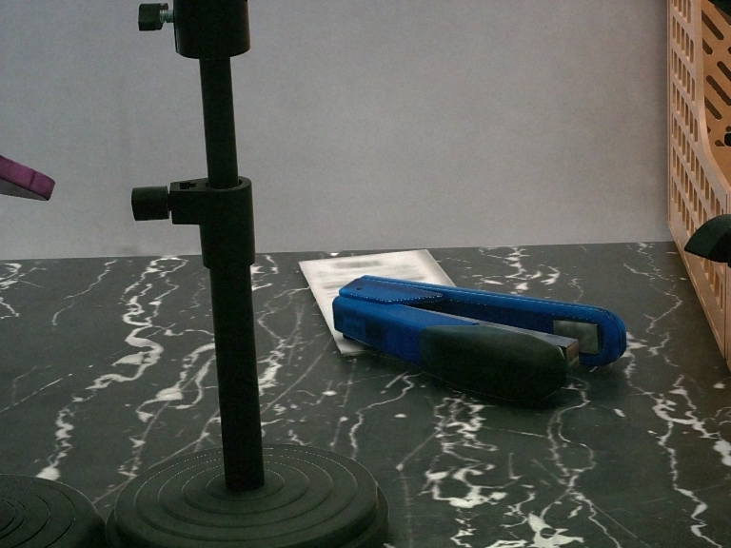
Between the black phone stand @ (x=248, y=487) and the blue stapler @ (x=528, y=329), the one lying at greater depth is the blue stapler.
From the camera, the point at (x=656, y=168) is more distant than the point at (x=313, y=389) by 244 millimetres.
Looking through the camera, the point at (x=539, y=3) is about 1074 millimetres away.
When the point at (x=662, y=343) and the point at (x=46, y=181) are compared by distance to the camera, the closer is the point at (x=46, y=181).
